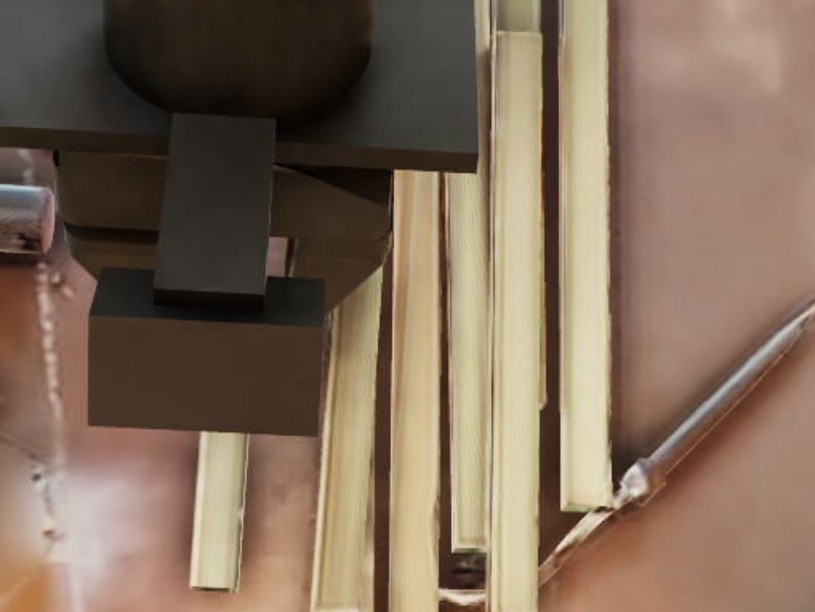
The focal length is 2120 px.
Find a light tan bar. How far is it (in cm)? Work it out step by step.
Location: (420, 245)
Opposite edges: (390, 406), (440, 407)
Size in the image = sqrt((440 - 390)^2 + (407 - 406)^2) = 50 px
True size: about 1.2 cm
Depth = focal length * true size / size in the image = 2120 * 1.2 / 50 = 50.9 cm
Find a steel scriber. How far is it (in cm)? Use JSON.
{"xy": [630, 489], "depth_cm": 54.5}
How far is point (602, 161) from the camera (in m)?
0.56
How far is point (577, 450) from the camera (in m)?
0.54
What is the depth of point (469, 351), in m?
0.54
